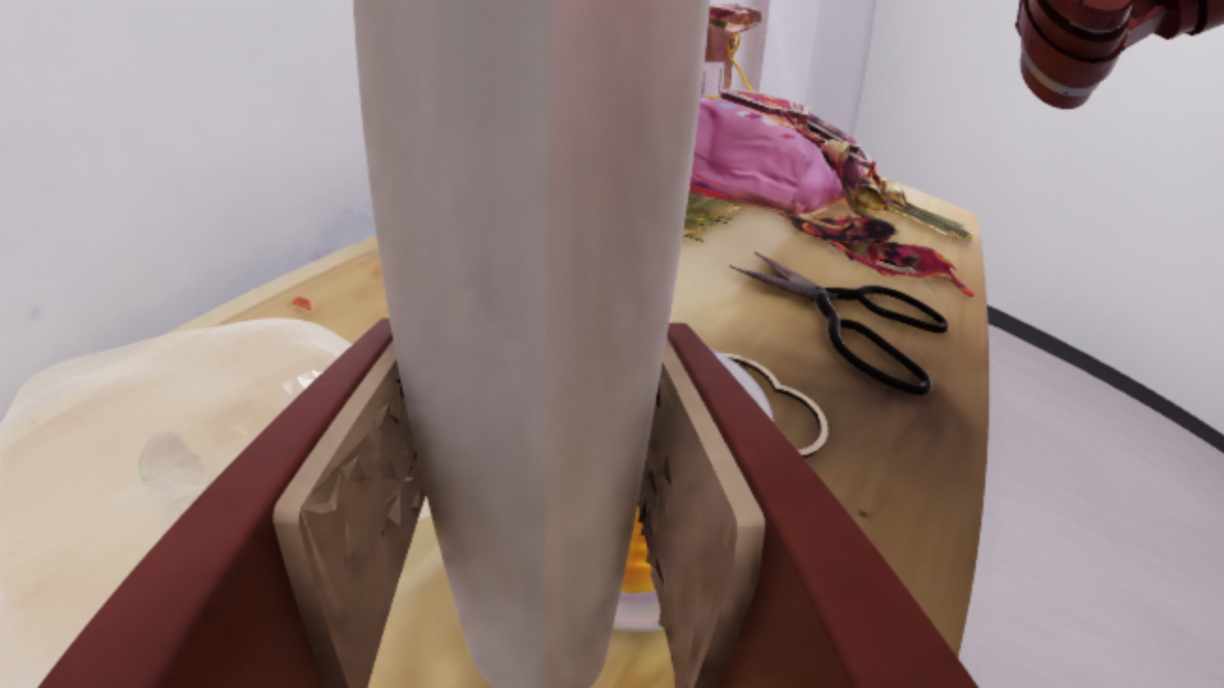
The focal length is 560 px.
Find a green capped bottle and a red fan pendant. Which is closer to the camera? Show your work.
Green capped bottle: at (517, 273), depth: about 3.6 cm
Red fan pendant: at (762, 102), depth: about 45.3 cm
Comparison: 3.6 < 45.3
Closer: green capped bottle
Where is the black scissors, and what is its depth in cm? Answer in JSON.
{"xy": [822, 303], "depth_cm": 30.3}
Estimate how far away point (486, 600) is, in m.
0.07
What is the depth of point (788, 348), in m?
0.28
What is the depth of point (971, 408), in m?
0.24
